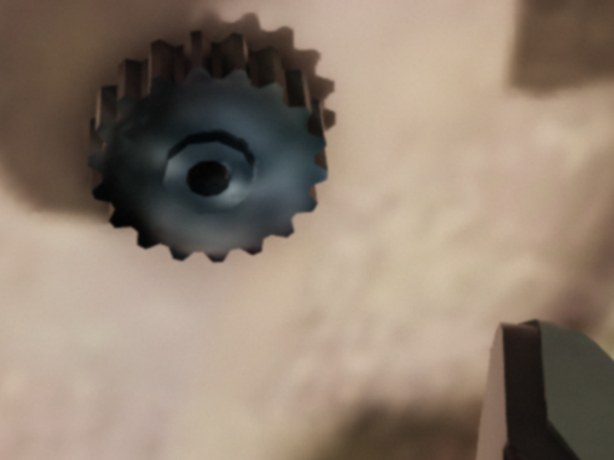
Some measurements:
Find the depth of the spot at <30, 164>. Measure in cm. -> 15 centimeters
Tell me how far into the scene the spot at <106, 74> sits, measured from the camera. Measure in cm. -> 15 centimeters
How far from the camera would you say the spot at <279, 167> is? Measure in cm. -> 14 centimeters
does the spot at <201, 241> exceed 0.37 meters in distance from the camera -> no
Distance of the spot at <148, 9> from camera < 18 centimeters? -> yes
